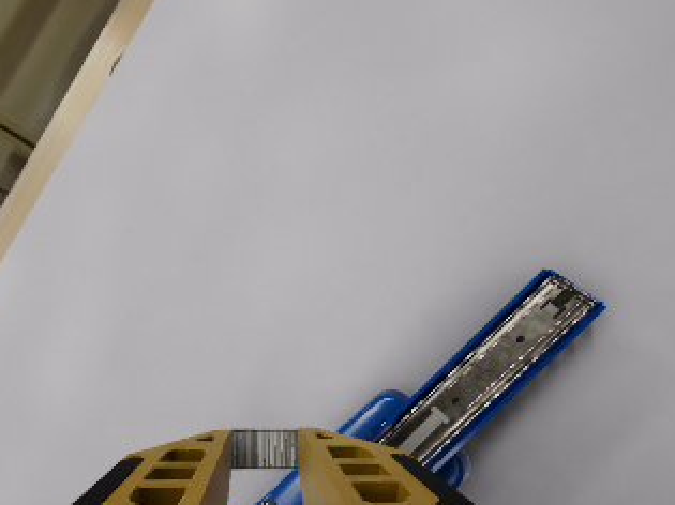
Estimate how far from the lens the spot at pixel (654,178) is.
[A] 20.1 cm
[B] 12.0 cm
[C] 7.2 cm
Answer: A
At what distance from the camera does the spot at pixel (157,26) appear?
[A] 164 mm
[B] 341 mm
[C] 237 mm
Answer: B
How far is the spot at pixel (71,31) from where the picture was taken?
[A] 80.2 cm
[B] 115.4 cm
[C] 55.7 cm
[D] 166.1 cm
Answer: B
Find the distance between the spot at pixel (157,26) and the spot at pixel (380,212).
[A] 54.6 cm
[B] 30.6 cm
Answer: B
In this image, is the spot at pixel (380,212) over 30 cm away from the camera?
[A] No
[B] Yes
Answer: A
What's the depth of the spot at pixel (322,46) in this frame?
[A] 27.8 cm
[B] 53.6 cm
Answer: A
